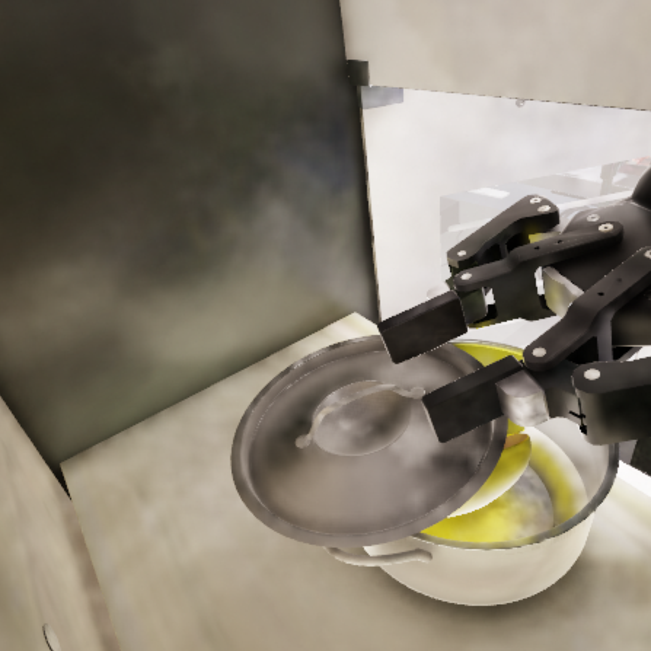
Tell me which of the surface at <565, 377> and the surface at <375, 200> is more distant from the lens. -> The surface at <375, 200>.
Between the surface at <427, 342> and the surface at <268, 375>, which is nearer the lens? -> The surface at <427, 342>.
How far off is the surface at <427, 342> from the surface at <407, 155> (metres)? -> ~0.170 meters.
Out of the surface at <309, 13> and the surface at <407, 155>, which one is the farther away? -> The surface at <407, 155>.
The surface at <268, 375> to the surface at <375, 200>, how far (metres)? -> ~0.143 meters.
Is the surface at <487, 152> in excess of 0.19 meters from the lens? (yes/no) -> Yes.
